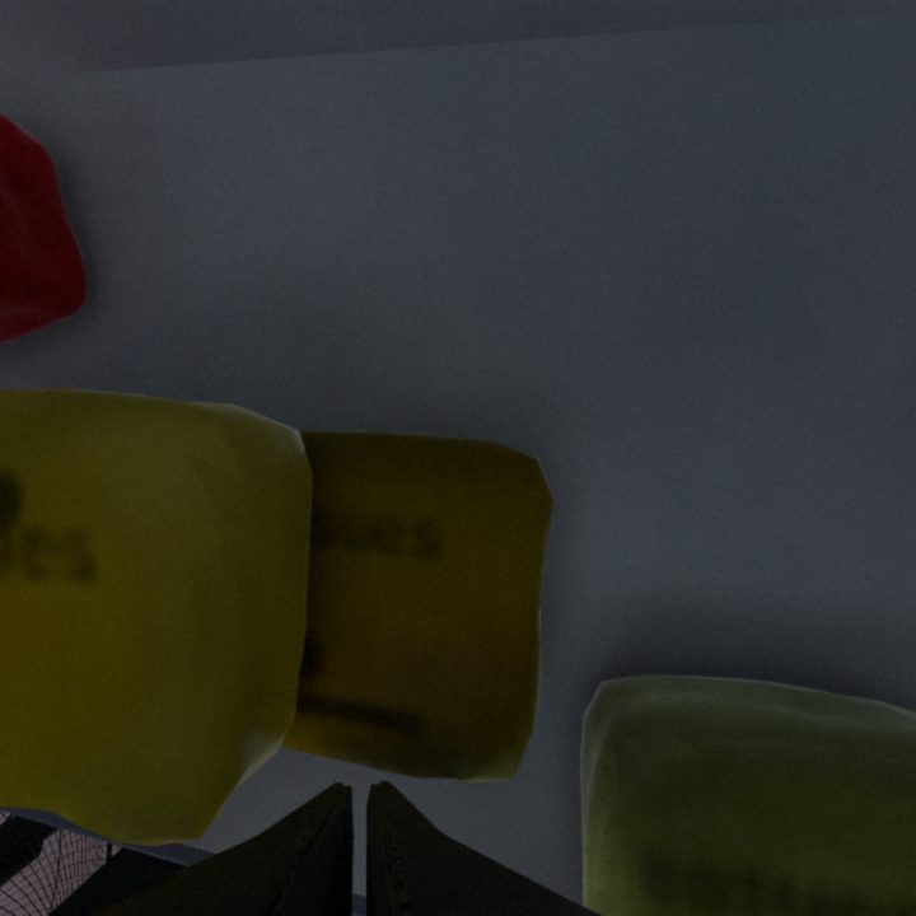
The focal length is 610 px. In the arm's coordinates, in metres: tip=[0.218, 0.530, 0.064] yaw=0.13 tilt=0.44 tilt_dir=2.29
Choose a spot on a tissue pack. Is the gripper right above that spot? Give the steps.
Tissue pack: at (101, 527)
Going straight down, the gripper lands at: (449, 619)
Offset right in the image ≈ -0.067 m
Offset up in the image ≈ 0.031 m
Image right, in the arm's axes = (cos(yaw), sin(yaw)) = (cos(0.13), sin(0.13)) = (0.992, 0.130)
Image up, in the arm's axes = (-sin(yaw), cos(yaw)) = (-0.130, 0.992)
Move = offset right × image right + offset up × image up = -0.067 × (0.992, 0.130) + 0.031 × (-0.130, 0.992) = (-0.070, 0.022) m
New position = tip + move = (0.218, 0.530) + (-0.070, 0.022) = (0.148, 0.552) m
Distance to move = √((-0.070)² + 0.022²) = 0.073 m
Lined up (within 0.02 m)? 0.073 ≥ 0.02, so no
